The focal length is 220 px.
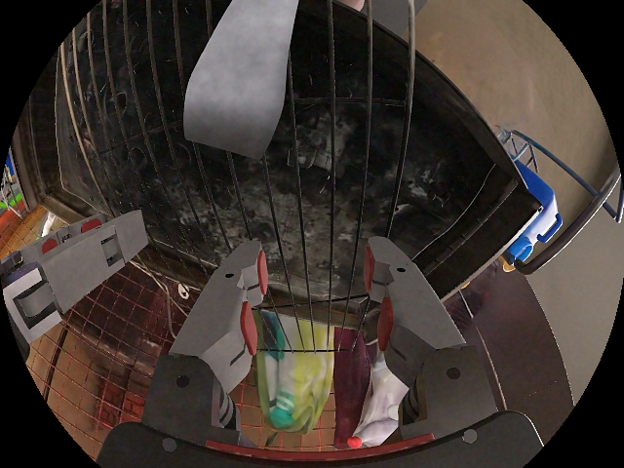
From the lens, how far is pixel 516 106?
67.6cm

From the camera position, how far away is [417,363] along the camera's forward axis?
7.9 centimetres

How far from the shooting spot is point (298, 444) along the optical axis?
72.9 centimetres

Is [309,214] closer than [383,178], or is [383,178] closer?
[383,178]

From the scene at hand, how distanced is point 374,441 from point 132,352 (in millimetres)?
917

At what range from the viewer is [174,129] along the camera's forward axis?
175 mm

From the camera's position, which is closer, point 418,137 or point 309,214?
point 418,137

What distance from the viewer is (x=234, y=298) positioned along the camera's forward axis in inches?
4.22

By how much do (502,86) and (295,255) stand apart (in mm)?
1342

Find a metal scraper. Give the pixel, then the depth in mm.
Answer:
[253, 92], 117 mm

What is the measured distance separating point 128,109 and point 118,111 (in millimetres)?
59

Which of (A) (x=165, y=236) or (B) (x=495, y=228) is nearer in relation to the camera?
(B) (x=495, y=228)

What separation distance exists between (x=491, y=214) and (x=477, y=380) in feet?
0.788

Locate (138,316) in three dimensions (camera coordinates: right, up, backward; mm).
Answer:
(-762, -363, -693)

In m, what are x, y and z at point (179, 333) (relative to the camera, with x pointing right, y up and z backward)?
(-0.061, -0.046, -0.080)

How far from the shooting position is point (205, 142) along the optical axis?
0.464 ft

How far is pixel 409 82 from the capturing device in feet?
0.357

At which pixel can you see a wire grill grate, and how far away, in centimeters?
(410, 52), 9.4 centimeters

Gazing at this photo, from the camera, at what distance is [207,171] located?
212 mm
